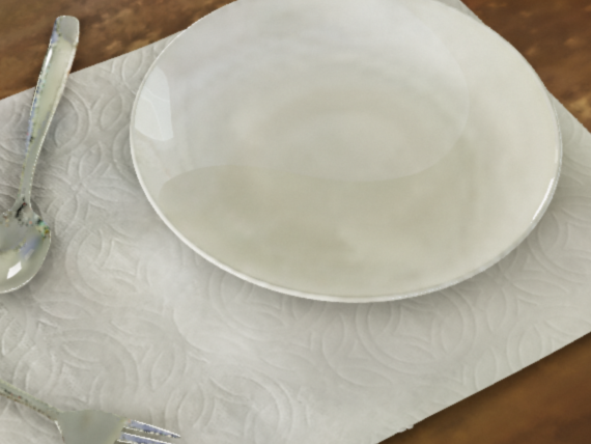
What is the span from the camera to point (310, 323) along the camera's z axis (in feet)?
2.20

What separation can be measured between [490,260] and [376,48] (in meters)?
0.17

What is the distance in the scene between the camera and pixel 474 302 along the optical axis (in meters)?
0.68

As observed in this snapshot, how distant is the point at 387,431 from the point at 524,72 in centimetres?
22.3

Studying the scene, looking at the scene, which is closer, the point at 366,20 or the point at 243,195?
the point at 243,195

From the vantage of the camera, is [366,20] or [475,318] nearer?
[475,318]

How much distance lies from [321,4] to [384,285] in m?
0.19

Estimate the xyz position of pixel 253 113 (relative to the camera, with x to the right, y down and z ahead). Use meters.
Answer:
(-0.022, -0.058, 0.749)

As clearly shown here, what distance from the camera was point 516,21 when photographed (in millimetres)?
813

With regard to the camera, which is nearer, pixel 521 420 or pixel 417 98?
pixel 521 420

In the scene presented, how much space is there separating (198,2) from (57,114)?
11.8 cm

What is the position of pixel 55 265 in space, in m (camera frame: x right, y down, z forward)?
(-0.118, 0.021, 0.692)

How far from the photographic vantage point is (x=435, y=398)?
2.112ft

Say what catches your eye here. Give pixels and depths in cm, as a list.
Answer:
- spoon (15,255): 69.2 cm
- silver fork (96,427): 63.2 cm
- white plate (427,111): 75.3 cm

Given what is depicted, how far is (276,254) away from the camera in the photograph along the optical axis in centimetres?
68.5

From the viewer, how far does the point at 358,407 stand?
0.64 m

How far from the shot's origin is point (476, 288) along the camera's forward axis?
68.6cm

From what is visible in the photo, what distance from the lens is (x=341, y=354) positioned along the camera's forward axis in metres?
0.66
